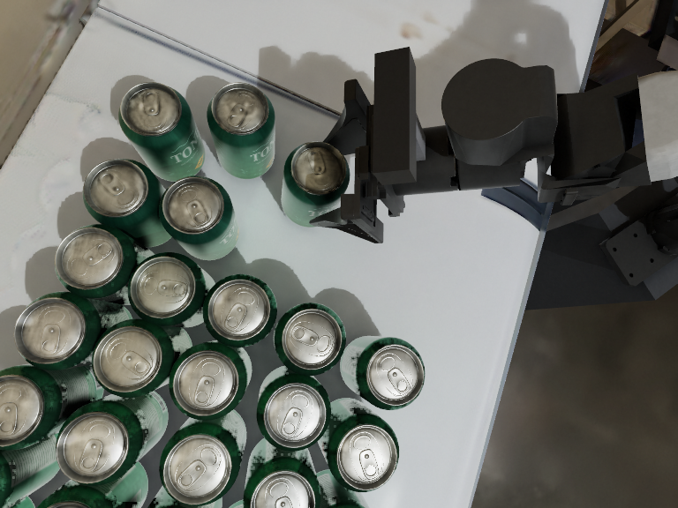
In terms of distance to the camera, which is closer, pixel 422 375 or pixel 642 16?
pixel 422 375

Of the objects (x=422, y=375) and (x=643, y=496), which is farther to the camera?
(x=643, y=496)

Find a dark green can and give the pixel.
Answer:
(48, 331)

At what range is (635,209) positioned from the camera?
0.61 metres

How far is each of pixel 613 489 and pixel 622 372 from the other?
15.35 inches

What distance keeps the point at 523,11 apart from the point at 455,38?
12.0 cm

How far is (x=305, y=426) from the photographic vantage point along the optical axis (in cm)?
37.6

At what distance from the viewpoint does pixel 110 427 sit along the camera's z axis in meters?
0.35

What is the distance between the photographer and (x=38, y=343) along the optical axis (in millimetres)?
355

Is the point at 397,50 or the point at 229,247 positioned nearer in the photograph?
the point at 397,50

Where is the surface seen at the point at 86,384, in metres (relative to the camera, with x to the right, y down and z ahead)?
(-0.241, 0.125, 0.413)

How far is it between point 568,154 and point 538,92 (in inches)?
3.02

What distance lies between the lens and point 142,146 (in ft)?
1.35

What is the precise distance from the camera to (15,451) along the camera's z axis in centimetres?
36.5

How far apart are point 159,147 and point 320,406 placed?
0.28m

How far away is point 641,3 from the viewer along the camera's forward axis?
3.865 feet

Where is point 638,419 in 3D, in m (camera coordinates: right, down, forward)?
(1.055, 0.583, 1.527)

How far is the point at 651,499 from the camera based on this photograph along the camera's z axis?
148.0 cm
